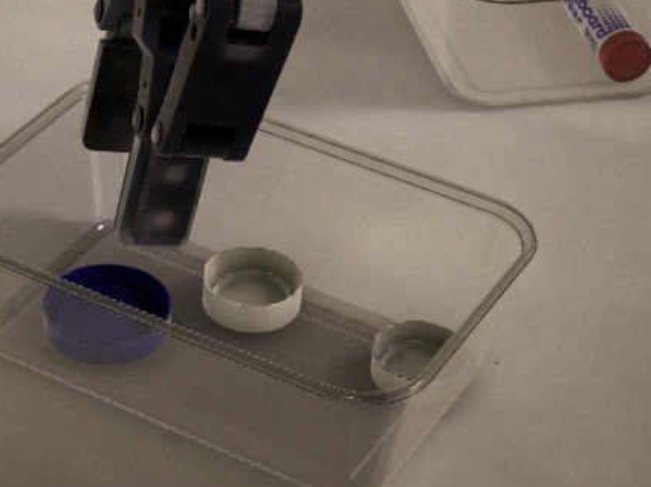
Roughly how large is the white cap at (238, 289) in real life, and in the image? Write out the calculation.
Physical span ≈ 3.2 cm
Edge pixels: (203, 289), (302, 289)
Apparent span = 302 - 203 = 99 px
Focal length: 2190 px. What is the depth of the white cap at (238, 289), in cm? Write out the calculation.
Distance from the camera = focal length · physical span / apparent span = 2190 · 3.2 / 99 = 70.8 cm
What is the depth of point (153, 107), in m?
0.613
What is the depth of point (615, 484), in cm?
65.3
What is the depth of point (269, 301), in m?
0.716
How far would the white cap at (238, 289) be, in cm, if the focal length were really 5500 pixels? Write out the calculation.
Distance from the camera = focal length · physical span / apparent span = 5500 · 3.2 / 99 = 177.8 cm
